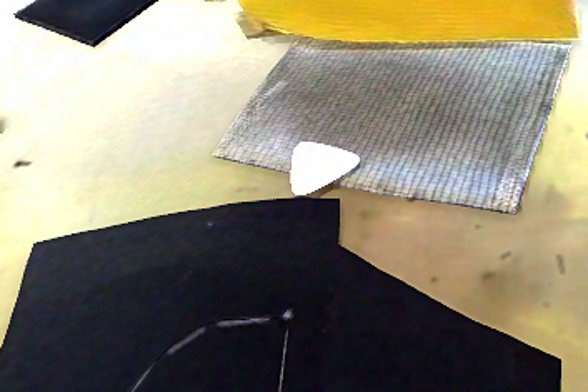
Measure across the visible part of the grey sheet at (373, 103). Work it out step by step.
Physical size ≈ 21.4 cm
Endpoints: (258, 86), (542, 130)
Apparent size = √((542 - 258)² + (130 - 86)²) = 287 px
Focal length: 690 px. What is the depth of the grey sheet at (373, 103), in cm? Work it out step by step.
Distance from the camera = focal length · physical size / apparent size = 690 · 21.4 / 287 = 51.4 cm
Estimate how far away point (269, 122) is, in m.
0.494
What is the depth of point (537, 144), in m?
0.443
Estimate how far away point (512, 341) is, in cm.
34.5
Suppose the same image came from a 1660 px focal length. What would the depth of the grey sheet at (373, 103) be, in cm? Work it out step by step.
Distance from the camera = focal length · physical size / apparent size = 1660 · 21.4 / 287 = 123.8 cm
